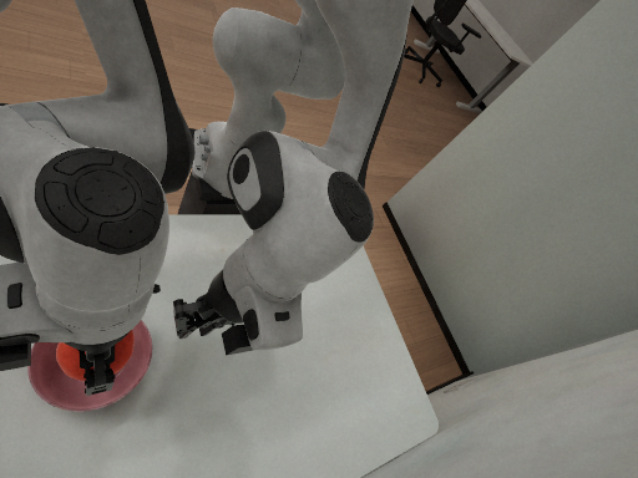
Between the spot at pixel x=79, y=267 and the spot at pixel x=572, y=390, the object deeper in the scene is the spot at pixel x=572, y=390.
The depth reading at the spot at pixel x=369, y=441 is 0.704m.
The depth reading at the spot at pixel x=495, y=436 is 0.590m.
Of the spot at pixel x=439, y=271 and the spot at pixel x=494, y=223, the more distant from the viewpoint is the spot at pixel x=439, y=271.
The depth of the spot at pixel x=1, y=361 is 0.283m.
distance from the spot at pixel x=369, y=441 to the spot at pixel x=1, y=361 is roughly 0.636m
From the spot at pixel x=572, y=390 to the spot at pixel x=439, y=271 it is 1.381m.
